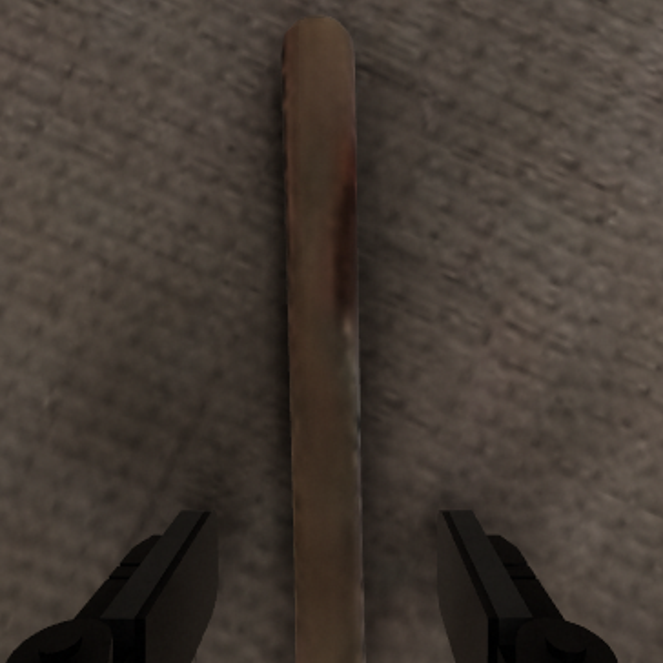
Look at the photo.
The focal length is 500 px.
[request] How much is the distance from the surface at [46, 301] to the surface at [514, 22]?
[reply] About 13.4 cm.
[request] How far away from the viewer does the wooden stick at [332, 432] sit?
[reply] About 11.0 cm.
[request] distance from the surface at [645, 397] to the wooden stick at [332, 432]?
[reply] About 7.9 cm.
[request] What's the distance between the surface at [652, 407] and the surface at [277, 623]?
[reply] About 10.8 cm.
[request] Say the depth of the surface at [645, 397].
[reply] About 12.2 cm.
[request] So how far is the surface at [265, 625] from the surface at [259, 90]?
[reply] About 13.3 cm.
